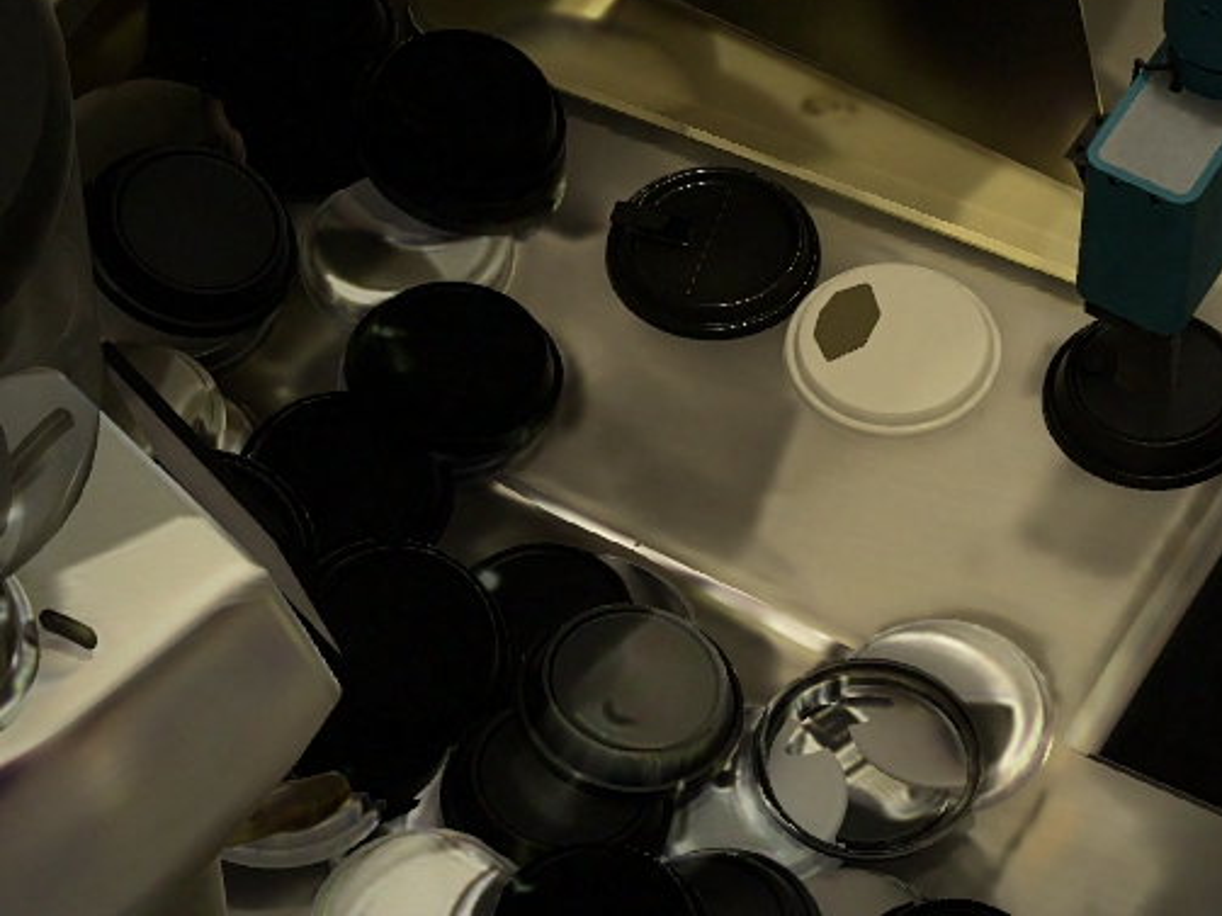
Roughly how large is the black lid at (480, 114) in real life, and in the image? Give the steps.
Actual size ≈ 9.1 cm
Endpoints: (352, 114), (566, 114)
Apparent size = 566 − 352 = 214 px
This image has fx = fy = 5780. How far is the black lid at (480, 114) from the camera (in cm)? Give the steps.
Depth = focal length × actual size ÷ apparent size = 5780 × 9.1 ÷ 214 = 245.8 cm
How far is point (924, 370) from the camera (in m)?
2.374
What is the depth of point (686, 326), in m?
2.396
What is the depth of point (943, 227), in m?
2.417
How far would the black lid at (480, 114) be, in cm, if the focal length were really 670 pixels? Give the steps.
Depth = focal length × actual size ÷ apparent size = 670 × 9.1 ÷ 214 = 28.5 cm
